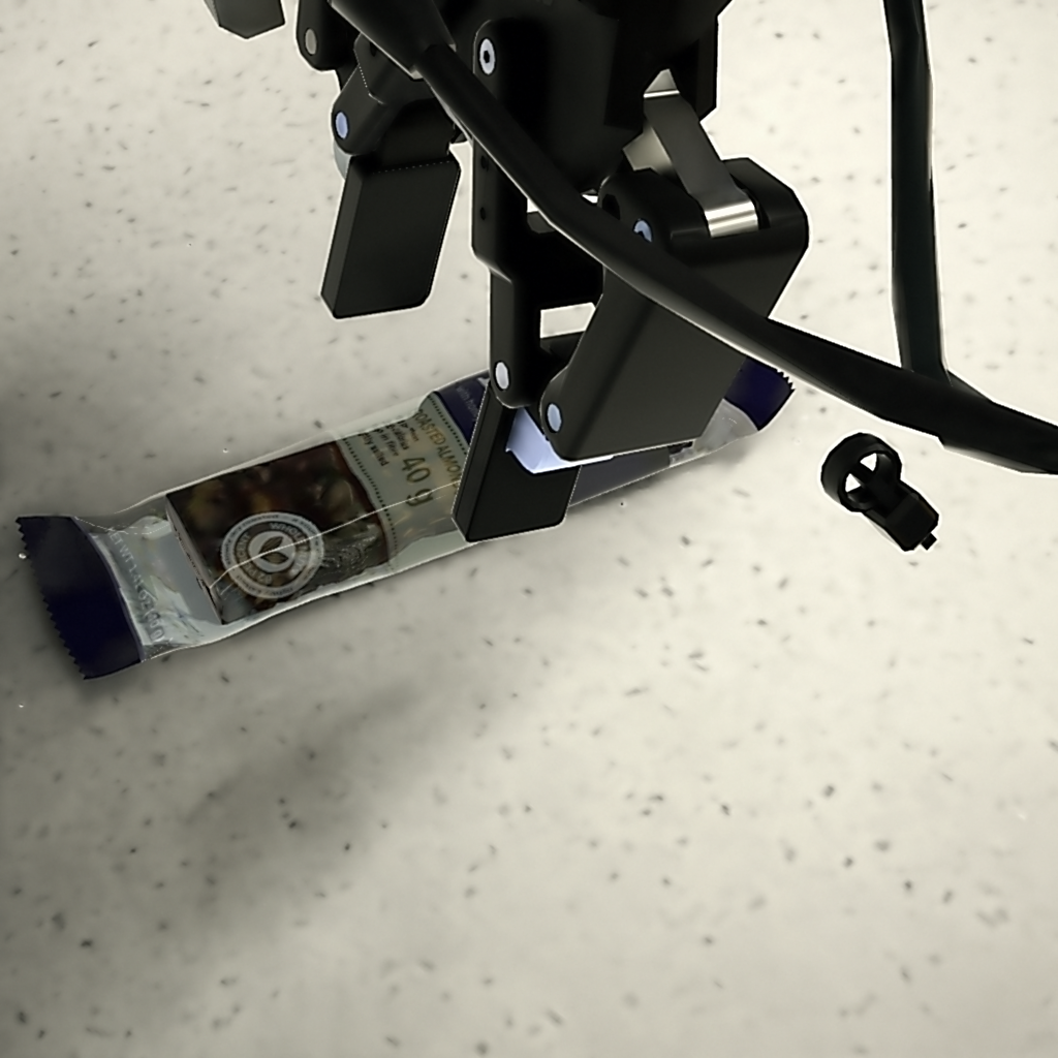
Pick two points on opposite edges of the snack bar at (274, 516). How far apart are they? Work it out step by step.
Actual size ≈ 3.2 cm
Edge pixels: (256, 458), (301, 603)
Size in the image = √((301 − 256)² + (603 − 458)²) = 152 px
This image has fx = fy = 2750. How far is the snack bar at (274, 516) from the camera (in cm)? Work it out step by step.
Depth = focal length × actual size / size in the image = 2750 × 3.2 / 152 = 57.9 cm
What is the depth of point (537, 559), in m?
0.570
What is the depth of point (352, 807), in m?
0.532
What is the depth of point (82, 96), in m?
0.657
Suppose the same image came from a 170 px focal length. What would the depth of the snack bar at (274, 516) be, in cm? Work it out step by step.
Depth = focal length × actual size / size in the image = 170 × 3.2 / 152 = 3.6 cm
